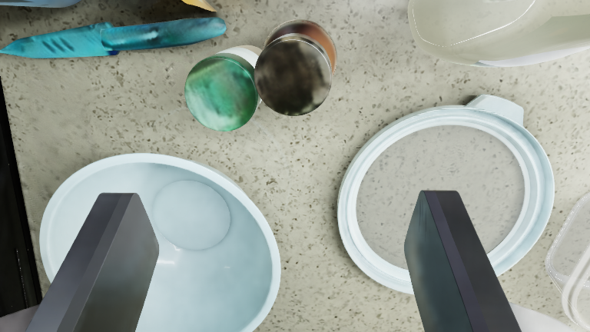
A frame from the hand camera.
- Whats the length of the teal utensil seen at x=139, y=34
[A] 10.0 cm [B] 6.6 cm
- [A] 10.0 cm
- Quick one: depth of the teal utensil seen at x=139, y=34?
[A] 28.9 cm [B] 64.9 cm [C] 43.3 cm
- [A] 28.9 cm
